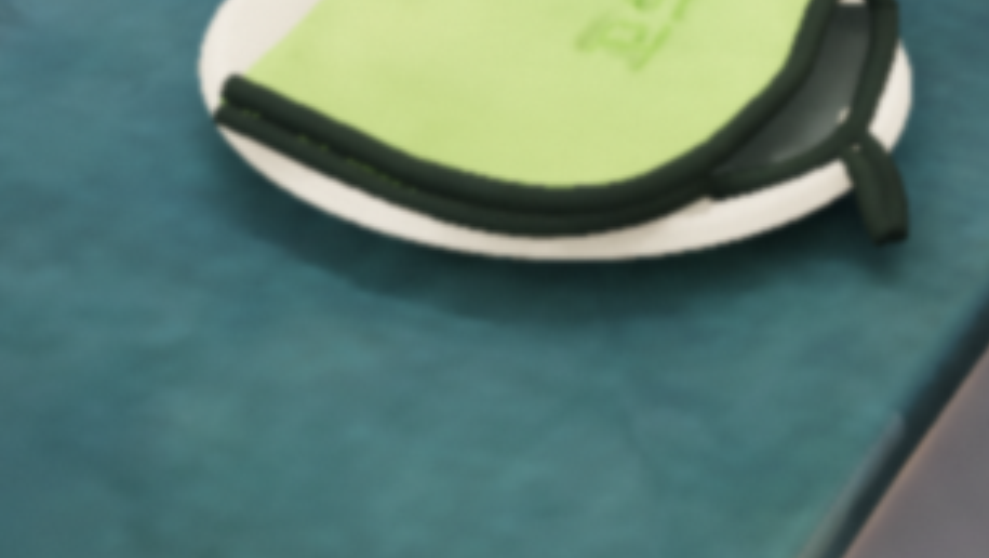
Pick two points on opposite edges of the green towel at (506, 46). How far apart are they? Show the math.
Physical size ≈ 17.5 cm
Edges: (285, 38), (894, 61)
Apparent size = sqrt((894 - 285)^2 + (61 - 38)^2) = 609 px
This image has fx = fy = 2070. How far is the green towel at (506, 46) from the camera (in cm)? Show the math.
Distance from the camera = focal length * physical size / apparent size = 2070 * 17.5 / 609 = 59.5 cm
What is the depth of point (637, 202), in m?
0.52
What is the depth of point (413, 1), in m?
0.62
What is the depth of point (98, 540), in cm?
45.5
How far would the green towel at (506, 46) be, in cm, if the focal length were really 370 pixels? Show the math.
Distance from the camera = focal length * physical size / apparent size = 370 * 17.5 / 609 = 10.6 cm
